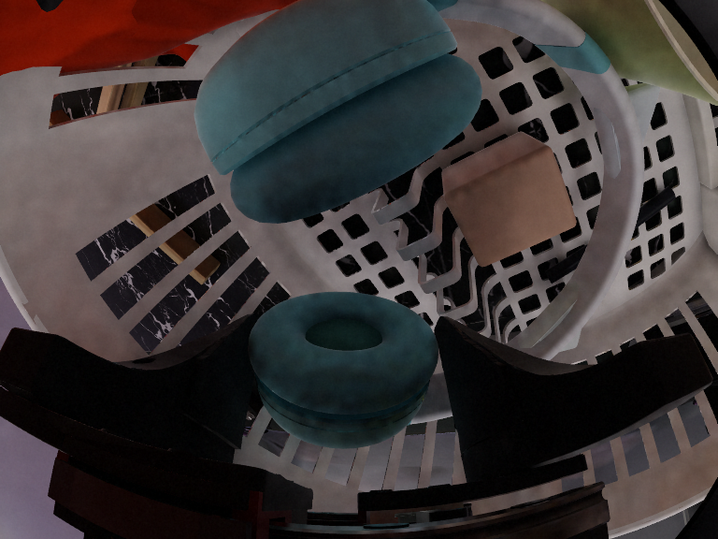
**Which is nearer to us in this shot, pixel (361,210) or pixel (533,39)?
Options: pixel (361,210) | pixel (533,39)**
pixel (533,39)

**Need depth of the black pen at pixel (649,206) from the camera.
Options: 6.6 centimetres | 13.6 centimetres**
13.6 centimetres

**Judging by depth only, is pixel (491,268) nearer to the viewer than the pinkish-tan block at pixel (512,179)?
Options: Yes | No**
No

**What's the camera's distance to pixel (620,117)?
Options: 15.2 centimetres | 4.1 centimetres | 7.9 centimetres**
7.9 centimetres

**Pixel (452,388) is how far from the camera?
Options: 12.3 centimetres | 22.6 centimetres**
12.3 centimetres

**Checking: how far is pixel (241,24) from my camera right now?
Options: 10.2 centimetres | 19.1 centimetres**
10.2 centimetres

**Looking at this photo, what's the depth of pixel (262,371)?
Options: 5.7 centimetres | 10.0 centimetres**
10.0 centimetres

